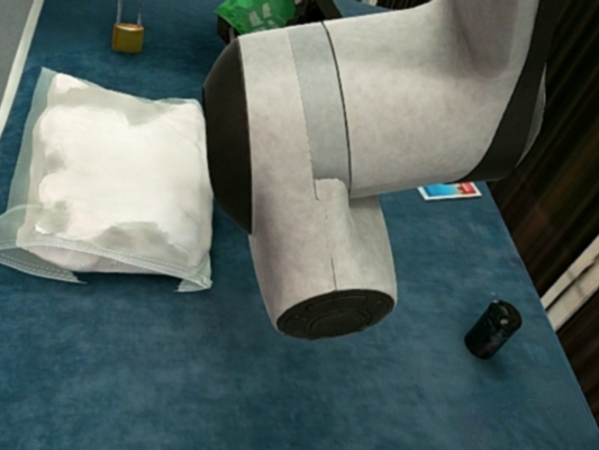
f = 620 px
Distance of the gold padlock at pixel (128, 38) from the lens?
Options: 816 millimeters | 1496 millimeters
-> 816 millimeters
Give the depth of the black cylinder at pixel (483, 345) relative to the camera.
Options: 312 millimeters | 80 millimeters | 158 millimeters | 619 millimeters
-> 619 millimeters
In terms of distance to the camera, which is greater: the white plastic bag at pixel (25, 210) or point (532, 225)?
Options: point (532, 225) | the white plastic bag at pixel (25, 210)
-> point (532, 225)
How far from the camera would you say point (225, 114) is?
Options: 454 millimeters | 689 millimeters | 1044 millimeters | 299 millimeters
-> 299 millimeters
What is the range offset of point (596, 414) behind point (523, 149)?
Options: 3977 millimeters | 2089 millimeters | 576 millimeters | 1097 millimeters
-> 576 millimeters
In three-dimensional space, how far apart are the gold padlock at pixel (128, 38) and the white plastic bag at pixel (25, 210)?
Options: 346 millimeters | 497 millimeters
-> 346 millimeters
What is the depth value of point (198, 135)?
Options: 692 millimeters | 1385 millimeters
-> 692 millimeters
